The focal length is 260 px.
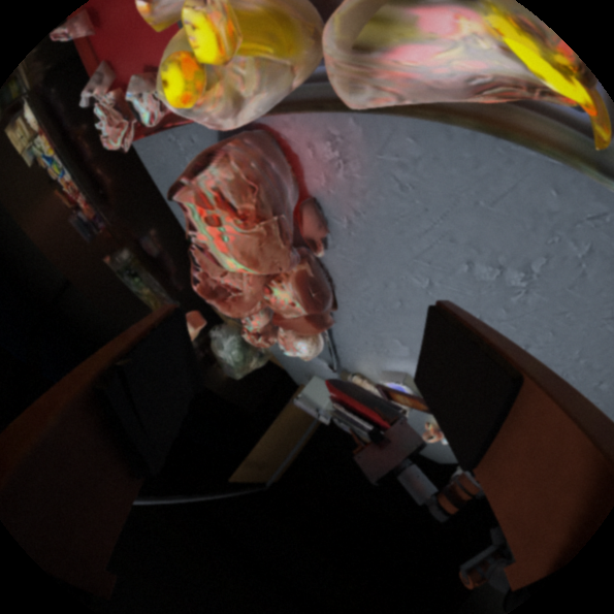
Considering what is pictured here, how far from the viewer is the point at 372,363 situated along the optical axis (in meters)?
0.66

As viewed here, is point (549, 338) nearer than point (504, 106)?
No

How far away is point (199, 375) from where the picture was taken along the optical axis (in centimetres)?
6.8

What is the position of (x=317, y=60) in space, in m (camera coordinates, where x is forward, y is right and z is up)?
(0.108, 0.007, 0.155)

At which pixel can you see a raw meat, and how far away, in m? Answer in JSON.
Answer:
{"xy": [249, 224], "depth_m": 0.266}

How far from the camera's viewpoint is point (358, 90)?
98mm

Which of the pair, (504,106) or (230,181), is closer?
(504,106)

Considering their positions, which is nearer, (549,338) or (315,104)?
(315,104)

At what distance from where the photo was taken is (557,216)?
0.13 m

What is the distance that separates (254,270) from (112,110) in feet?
1.38

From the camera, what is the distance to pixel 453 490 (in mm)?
334

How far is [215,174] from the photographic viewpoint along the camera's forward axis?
0.23m

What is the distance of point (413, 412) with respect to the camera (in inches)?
31.07

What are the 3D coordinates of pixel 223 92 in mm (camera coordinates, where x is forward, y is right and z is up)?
(89, -40, 104)

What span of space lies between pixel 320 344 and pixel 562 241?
0.57m

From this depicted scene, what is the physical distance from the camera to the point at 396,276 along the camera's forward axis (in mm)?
341

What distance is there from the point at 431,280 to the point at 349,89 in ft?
0.85

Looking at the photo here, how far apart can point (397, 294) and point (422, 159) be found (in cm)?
21.8
